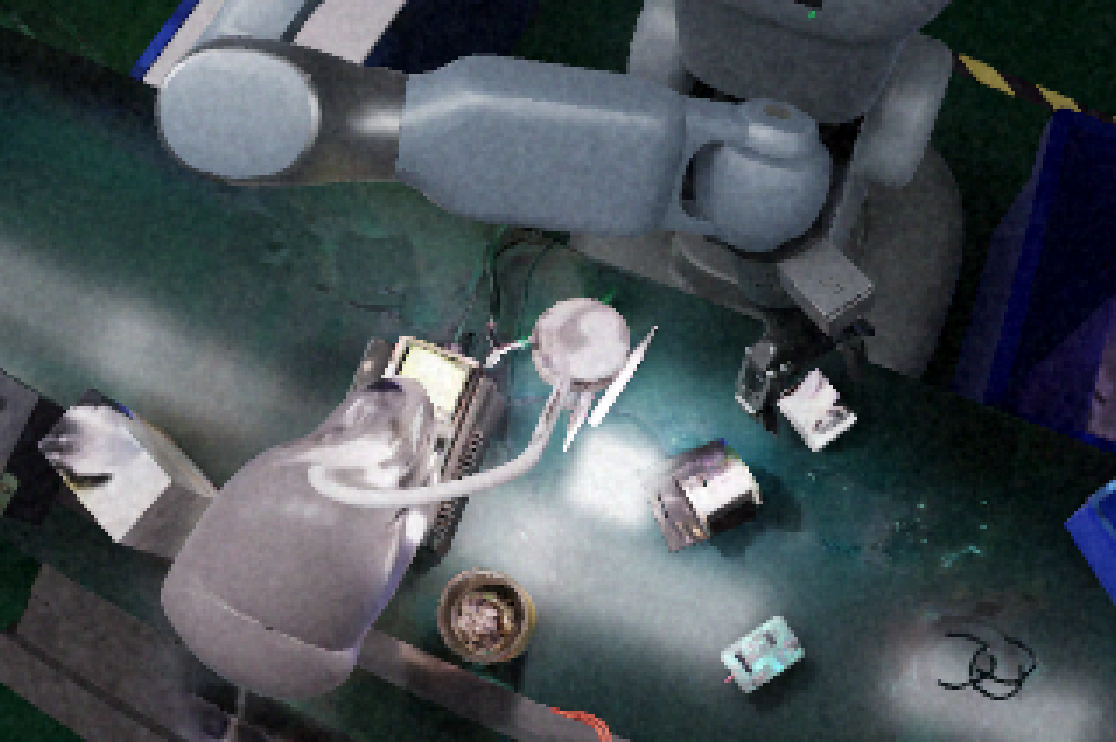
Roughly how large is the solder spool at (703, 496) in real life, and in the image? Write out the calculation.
Real size ≈ 8.1 cm
Opposite edges: (686, 451), (719, 535)
Size in the image = √((719 − 686)² + (535 − 451)²) = 90 px
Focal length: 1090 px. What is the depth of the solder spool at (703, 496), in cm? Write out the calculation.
Distance from the camera = focal length × real size / size in the image = 1090 × 8.1 / 90 = 98.1 cm
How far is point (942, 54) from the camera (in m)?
0.915
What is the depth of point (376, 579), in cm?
70.9
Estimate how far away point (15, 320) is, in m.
1.009
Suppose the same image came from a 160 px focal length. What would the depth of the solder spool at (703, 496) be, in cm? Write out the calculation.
Distance from the camera = focal length × real size / size in the image = 160 × 8.1 / 90 = 14.4 cm
